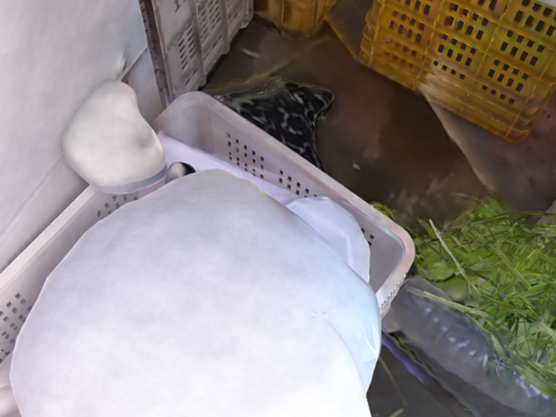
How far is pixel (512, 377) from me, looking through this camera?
1170mm.

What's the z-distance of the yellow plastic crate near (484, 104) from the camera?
1424mm.

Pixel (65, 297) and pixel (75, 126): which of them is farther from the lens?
Pixel (75, 126).

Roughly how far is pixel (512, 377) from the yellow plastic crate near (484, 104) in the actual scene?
512mm.

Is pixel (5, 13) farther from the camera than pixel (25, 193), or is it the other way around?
Pixel (25, 193).

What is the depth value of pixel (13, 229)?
1010mm.

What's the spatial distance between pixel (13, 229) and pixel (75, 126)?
156mm.

